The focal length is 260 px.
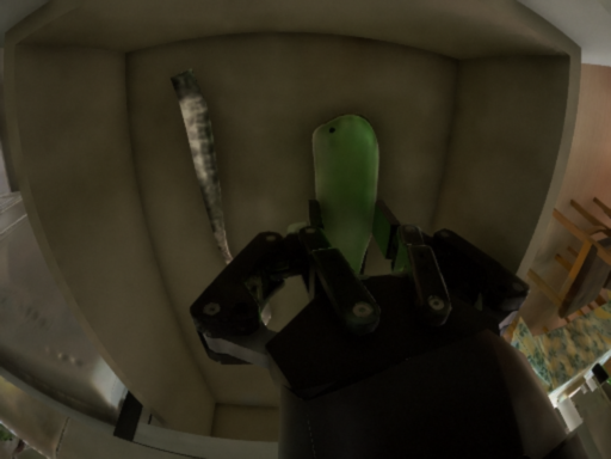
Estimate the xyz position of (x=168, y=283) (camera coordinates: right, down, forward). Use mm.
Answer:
(-127, 50, 219)

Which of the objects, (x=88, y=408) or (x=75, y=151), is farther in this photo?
(x=88, y=408)

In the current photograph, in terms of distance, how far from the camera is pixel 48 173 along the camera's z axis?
3.24 inches

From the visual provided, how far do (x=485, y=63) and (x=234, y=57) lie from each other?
0.517 feet

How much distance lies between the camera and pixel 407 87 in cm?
15.1

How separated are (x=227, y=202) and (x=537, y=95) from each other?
204 mm

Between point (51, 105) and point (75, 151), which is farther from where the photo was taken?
point (75, 151)

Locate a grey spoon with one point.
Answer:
[198, 126]

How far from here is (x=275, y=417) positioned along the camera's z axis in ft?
1.07

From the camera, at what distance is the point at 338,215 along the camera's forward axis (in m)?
0.16

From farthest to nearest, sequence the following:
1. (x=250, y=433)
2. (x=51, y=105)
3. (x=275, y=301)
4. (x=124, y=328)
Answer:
(x=250, y=433) > (x=275, y=301) > (x=124, y=328) > (x=51, y=105)

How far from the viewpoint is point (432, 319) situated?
0.07 m

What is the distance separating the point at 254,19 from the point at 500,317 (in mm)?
180

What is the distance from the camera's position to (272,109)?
0.511 feet

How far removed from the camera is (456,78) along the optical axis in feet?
0.48

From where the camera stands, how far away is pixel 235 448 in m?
0.17

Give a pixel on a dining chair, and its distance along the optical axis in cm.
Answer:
[576, 282], 77.5 cm

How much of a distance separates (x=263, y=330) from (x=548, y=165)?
0.14m

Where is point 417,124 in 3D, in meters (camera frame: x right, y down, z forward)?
(0.078, -0.073, 0.163)
